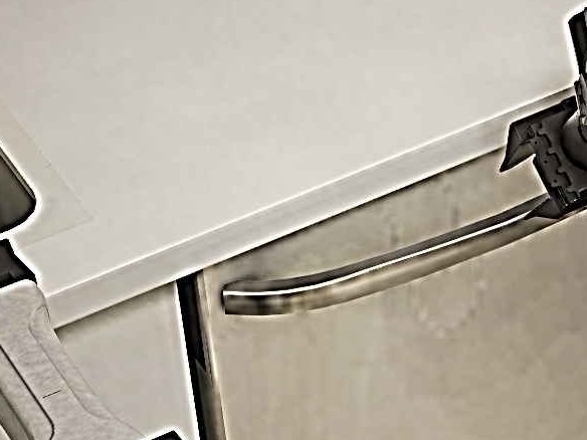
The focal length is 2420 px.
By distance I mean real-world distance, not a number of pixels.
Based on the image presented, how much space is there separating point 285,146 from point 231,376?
23.4 centimetres

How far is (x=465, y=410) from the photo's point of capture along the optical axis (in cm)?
254.1

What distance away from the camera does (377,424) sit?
2.49 meters

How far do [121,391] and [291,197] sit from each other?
0.26 metres

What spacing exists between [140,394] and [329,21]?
16.84 inches

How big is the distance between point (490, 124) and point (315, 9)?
0.26m

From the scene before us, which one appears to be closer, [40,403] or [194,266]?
[40,403]

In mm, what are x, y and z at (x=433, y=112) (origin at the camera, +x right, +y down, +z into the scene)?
(134, -103, 2314)

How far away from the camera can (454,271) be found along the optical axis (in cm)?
241.5

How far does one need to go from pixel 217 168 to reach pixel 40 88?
0.752ft

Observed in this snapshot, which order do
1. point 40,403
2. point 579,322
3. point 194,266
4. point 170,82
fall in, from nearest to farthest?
point 40,403
point 194,266
point 170,82
point 579,322

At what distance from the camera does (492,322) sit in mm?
2484

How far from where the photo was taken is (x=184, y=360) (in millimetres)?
2323

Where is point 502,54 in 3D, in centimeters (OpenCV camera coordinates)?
(20.5, -16.3, 237.6)

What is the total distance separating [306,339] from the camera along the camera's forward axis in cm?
236.6

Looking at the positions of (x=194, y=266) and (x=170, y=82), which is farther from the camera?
(x=170, y=82)

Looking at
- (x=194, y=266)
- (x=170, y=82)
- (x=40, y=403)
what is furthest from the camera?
(x=170, y=82)

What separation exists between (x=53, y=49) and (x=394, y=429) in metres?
0.52

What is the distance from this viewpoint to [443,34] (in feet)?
7.91

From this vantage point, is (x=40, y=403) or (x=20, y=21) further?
(x=20, y=21)

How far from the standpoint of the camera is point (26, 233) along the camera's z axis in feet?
7.29

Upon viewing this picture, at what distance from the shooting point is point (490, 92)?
2330mm

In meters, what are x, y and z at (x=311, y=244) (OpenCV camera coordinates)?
(0.017, 0.023, 2.298)
